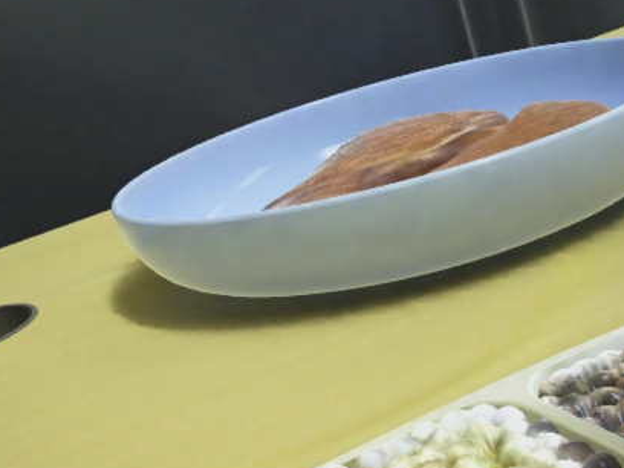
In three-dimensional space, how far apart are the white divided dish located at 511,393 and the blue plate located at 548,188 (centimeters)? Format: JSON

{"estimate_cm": 12.4}

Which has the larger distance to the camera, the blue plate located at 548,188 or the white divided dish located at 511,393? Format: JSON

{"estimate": "blue plate"}

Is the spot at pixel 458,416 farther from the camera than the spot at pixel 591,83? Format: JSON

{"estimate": false}

